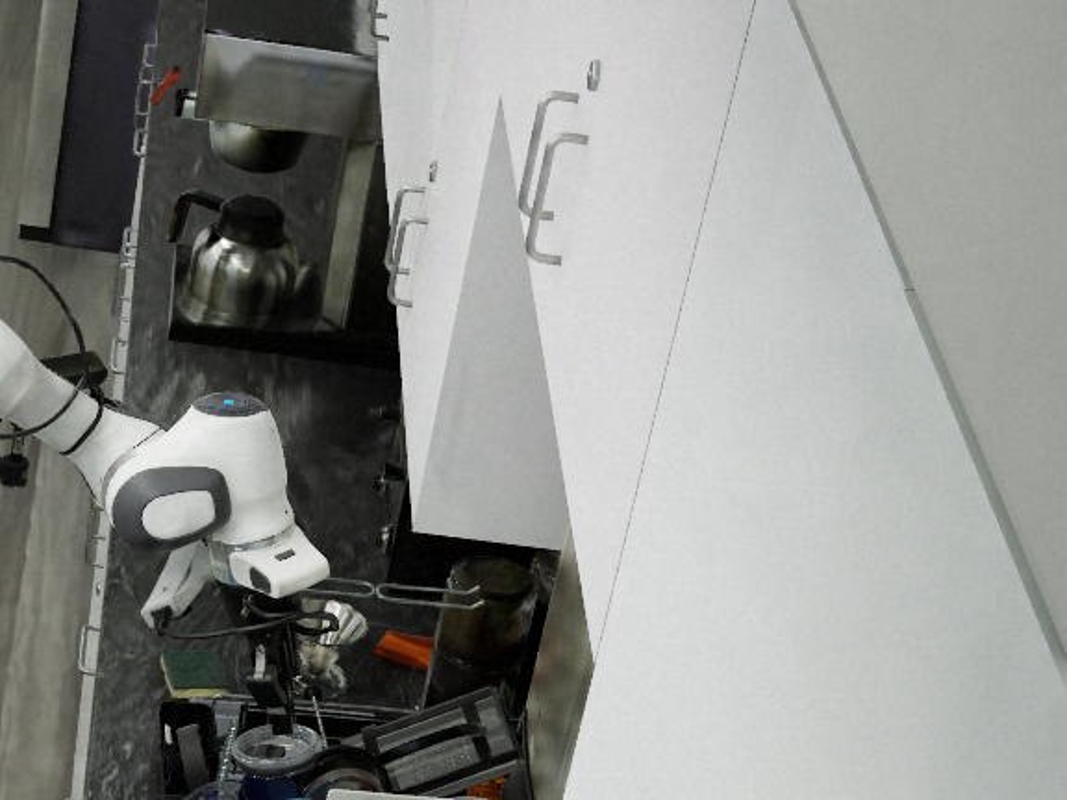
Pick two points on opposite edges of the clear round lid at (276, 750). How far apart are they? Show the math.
True size ≈ 8.7 cm
Endpoints: (232, 750), (320, 750)
Apparent size = 320 - 232 = 88 px
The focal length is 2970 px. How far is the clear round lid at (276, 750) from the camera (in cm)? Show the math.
Distance from the camera = focal length * true size / apparent size = 2970 * 8.7 / 88 = 293.6 cm
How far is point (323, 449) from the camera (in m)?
4.06
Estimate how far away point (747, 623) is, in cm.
153.4
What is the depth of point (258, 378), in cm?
421.1
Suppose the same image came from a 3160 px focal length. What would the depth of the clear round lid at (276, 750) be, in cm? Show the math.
Distance from the camera = focal length * true size / apparent size = 3160 * 8.7 / 88 = 312.4 cm
